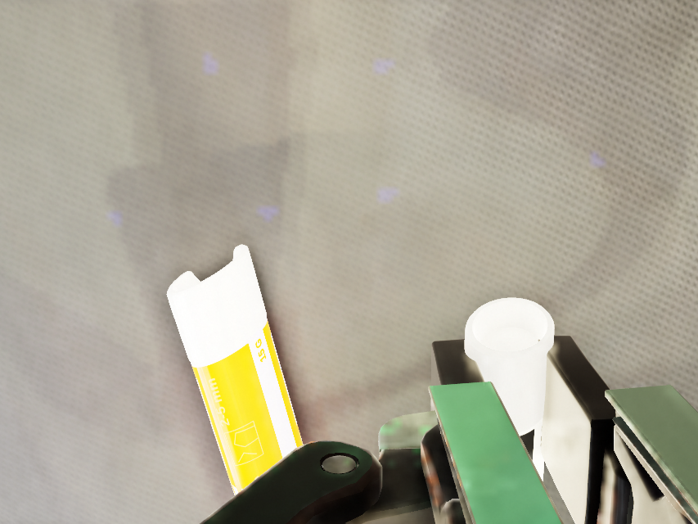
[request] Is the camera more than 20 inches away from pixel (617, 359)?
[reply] Nope.
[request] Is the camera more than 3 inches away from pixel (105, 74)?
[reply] Yep.
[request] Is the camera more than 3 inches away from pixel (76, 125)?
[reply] Yep.
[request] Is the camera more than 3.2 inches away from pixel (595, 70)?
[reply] Yep.
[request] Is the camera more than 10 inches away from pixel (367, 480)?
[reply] Nope.
